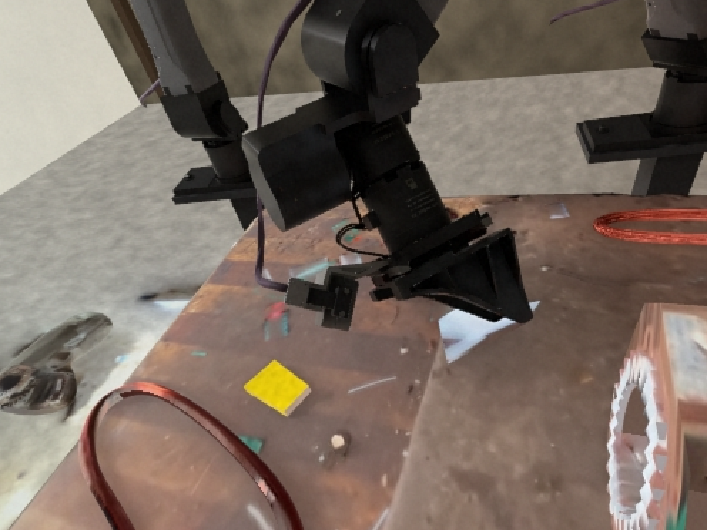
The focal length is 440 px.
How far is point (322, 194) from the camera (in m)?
0.320
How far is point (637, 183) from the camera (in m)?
0.632
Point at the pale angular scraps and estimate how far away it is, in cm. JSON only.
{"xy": [456, 338], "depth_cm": 39.8}
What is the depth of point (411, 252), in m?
0.322
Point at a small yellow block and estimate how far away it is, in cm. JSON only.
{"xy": [277, 386], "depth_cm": 39.4}
